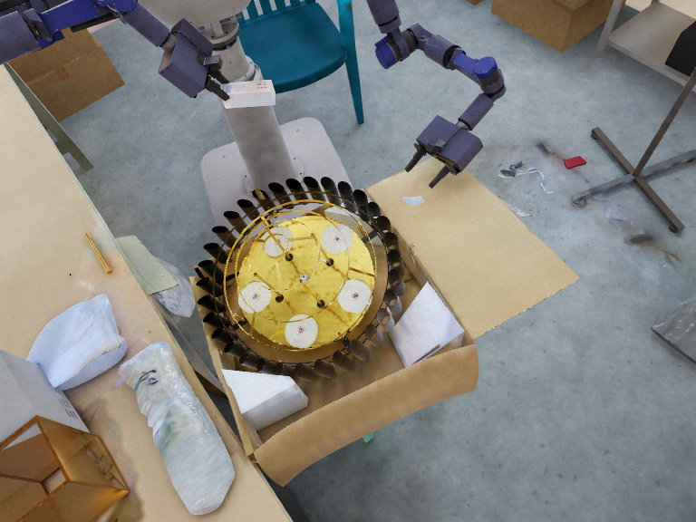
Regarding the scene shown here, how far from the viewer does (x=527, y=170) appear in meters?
2.275

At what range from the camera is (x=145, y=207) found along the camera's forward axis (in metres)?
2.418

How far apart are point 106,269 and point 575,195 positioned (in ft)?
6.033

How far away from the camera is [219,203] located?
6.517 ft

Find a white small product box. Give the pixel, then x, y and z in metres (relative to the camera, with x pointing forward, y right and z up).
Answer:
(265, 90), at (1.141, -0.187, 0.390)

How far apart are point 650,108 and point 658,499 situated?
68.37 inches

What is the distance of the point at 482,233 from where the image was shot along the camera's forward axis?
3.931 feet

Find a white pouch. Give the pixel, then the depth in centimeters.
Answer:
(71, 352), 110.1 centimeters

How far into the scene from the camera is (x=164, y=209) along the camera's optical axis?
7.871 feet

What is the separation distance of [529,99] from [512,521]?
6.233 feet

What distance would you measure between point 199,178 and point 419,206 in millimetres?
1522

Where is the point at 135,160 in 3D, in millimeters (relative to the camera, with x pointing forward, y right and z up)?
(2579, -1097, 517)

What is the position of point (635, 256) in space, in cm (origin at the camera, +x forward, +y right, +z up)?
(201.2, 115.8, 2.0)

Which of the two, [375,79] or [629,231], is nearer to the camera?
[629,231]

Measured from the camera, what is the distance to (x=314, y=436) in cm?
104.5

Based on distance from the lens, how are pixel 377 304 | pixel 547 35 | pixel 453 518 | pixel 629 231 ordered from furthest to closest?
1. pixel 547 35
2. pixel 629 231
3. pixel 453 518
4. pixel 377 304

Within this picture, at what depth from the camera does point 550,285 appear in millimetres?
1089

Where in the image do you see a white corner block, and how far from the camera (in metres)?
(255, 389), 1.081 metres

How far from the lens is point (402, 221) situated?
1268 mm

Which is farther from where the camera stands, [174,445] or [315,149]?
[315,149]
